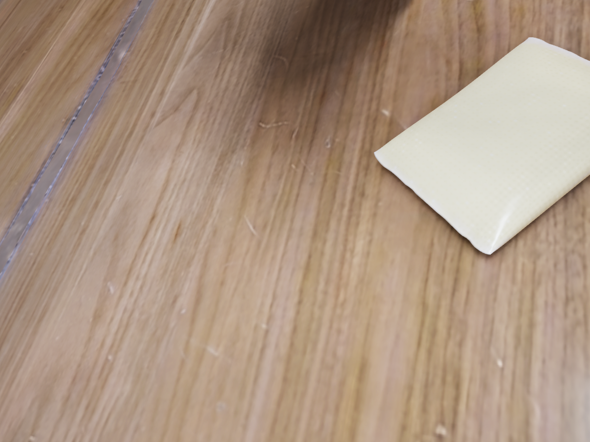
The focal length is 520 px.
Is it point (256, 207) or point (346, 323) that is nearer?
point (346, 323)

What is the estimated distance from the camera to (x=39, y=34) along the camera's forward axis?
1.680 feet

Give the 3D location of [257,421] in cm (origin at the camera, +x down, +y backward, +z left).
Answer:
(8.5, -22.0, 1.6)

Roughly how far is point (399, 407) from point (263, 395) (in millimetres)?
59

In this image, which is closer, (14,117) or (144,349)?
(144,349)

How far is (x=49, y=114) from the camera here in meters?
0.421

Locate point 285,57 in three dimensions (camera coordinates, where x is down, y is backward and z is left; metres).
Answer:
(-0.109, -0.346, 0.007)

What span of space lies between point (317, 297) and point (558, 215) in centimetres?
10.9

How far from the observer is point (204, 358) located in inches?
9.68

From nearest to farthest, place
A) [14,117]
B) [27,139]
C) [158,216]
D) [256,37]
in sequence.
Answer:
[158,216]
[256,37]
[27,139]
[14,117]

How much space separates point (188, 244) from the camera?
0.289 meters

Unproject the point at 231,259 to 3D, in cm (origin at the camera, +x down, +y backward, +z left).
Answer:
(2.0, -27.2, 3.3)

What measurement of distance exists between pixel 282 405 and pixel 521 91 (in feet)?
0.586

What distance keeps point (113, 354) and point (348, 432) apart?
0.132 meters

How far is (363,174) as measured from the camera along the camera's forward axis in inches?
10.60

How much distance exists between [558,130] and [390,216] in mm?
81

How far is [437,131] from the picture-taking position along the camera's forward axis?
0.808ft

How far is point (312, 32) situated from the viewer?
35.0 centimetres

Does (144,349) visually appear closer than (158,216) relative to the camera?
Yes

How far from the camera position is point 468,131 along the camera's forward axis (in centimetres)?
23.9

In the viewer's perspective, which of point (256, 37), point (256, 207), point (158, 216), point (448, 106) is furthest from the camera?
point (256, 37)

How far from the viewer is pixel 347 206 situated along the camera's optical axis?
0.860 feet

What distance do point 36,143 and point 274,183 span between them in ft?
0.745
